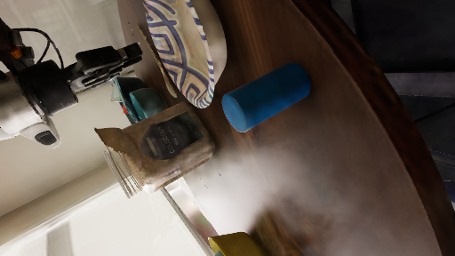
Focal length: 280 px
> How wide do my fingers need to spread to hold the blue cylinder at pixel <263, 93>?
28 millimeters
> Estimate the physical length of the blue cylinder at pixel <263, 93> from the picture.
65 millimeters
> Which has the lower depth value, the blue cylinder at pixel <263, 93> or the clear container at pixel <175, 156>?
The blue cylinder
